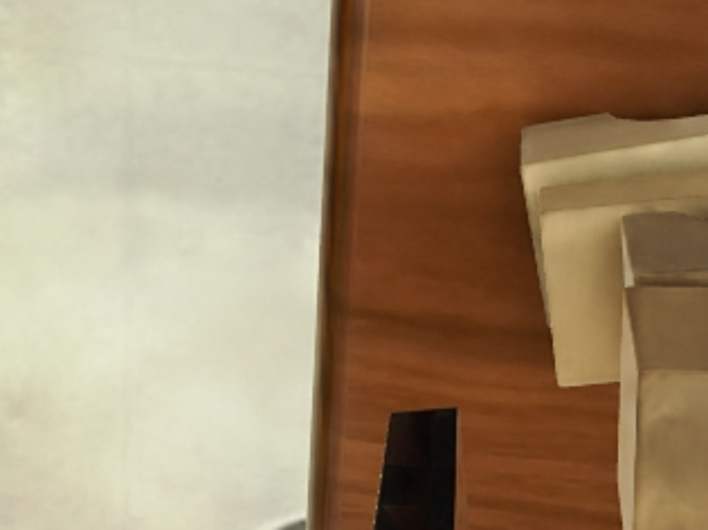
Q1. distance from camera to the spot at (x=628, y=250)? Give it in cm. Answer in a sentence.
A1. The distance between the lens and the spot at (x=628, y=250) is 20.8 cm.

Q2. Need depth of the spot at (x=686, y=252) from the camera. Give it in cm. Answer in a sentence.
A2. The spot at (x=686, y=252) is at a depth of 20.4 cm.

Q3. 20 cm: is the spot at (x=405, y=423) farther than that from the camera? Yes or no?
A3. No

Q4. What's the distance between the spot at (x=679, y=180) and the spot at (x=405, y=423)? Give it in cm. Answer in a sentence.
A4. Measured in 3D, the distance from the spot at (x=679, y=180) to the spot at (x=405, y=423) is 9.2 cm.

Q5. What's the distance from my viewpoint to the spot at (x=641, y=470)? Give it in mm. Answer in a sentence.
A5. The spot at (x=641, y=470) lies at roughly 173 mm from the camera.

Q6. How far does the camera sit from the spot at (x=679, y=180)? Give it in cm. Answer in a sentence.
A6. The camera sees the spot at (x=679, y=180) at a depth of 23.2 cm.

